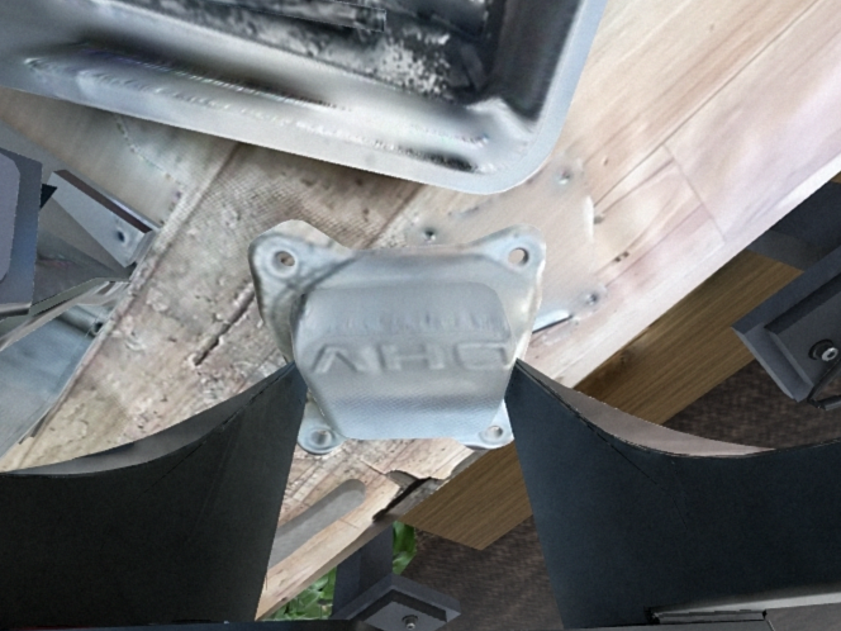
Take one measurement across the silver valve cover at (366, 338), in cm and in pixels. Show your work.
Real span ~ 9.8 cm
Edge pixels: (272, 337), (529, 341)
Span in the image = sqrt((529 - 272)**2 + (341 - 337)**2) = 257 px
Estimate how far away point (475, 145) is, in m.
0.183
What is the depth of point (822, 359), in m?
0.259
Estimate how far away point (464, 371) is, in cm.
12.5
